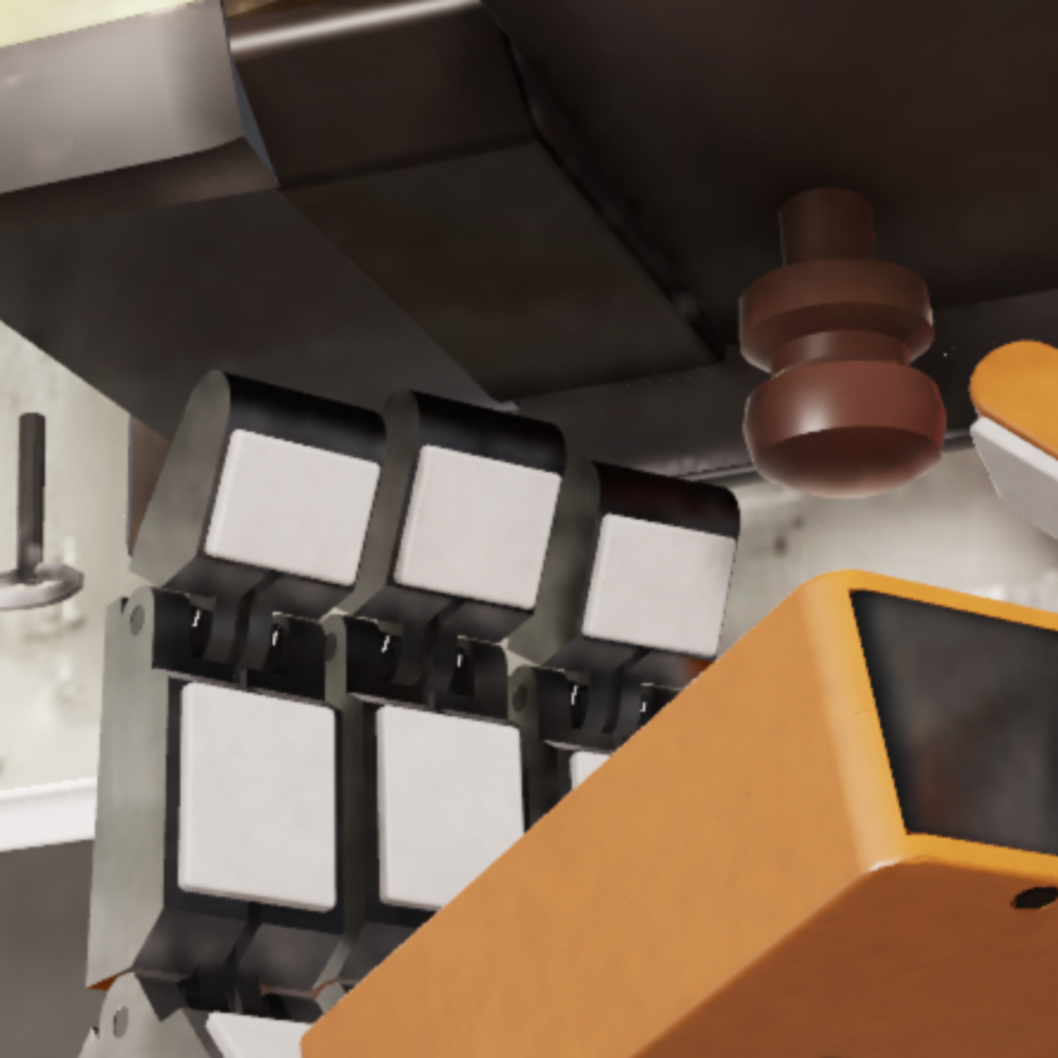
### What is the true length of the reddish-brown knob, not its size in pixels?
2.1 inches

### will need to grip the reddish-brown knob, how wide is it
1.3 inches

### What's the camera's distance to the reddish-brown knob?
20.4 inches

